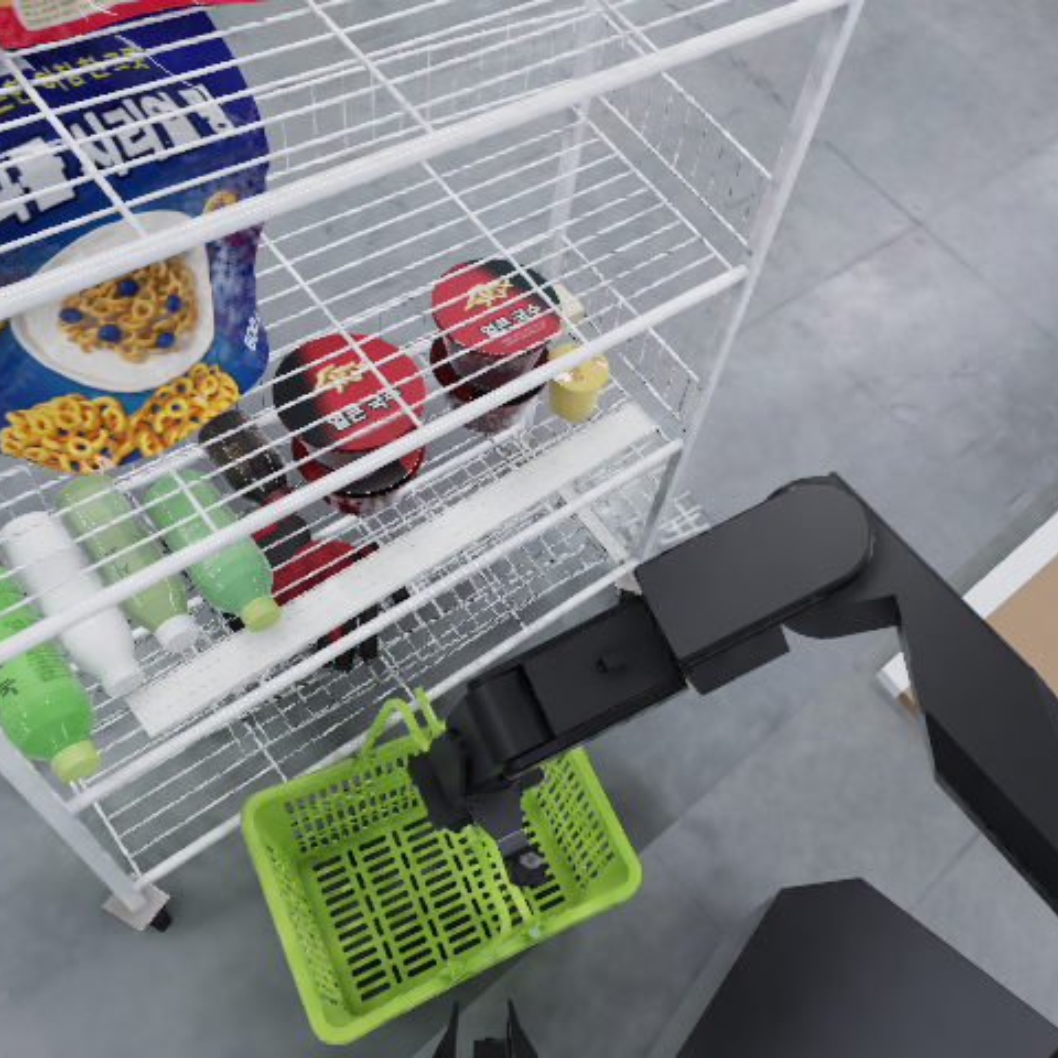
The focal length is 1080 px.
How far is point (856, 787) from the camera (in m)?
1.433
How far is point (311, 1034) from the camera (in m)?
1.153
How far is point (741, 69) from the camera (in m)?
2.170
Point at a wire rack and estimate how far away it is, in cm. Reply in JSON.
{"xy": [71, 276], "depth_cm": 48.6}
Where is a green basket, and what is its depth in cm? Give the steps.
Location: (270, 845)
Edges: (367, 734), (487, 967)
Size in the image = √((487 − 367)² + (967 − 734)²) = 262 px
True size ≈ 26.3 cm
Depth = focal length × true size ÷ size in the image = 1080 × 26.3 ÷ 262 = 108.4 cm
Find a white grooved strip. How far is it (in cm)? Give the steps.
Location: (439, 536)
Edges: (137, 718), (641, 416)
Size in the image = √((641 − 137)² + (718 − 416)²) = 588 px
True size ≈ 56.7 cm
Depth = focal length × true size ÷ size in the image = 1080 × 56.7 ÷ 588 = 104.1 cm
